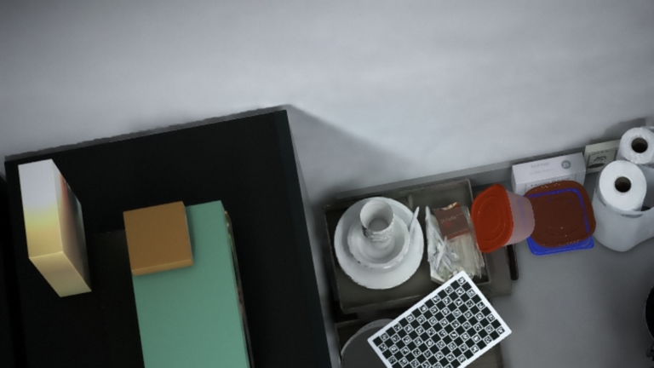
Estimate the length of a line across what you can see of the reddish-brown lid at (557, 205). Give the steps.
Real size ≈ 17.0 cm
Edge pixels: (553, 182), (566, 245)
Size in the image = √((566 - 553)² + (245 - 182)²) = 64 px
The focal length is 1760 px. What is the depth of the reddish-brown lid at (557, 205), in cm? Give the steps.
Depth = focal length × real size / size in the image = 1760 × 17.0 / 64 = 467.5 cm
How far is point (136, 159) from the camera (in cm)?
387.8
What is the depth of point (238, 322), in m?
3.588
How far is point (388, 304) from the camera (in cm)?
446.4
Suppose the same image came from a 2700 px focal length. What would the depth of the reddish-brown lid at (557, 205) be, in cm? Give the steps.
Depth = focal length × real size / size in the image = 2700 × 17.0 / 64 = 717.2 cm
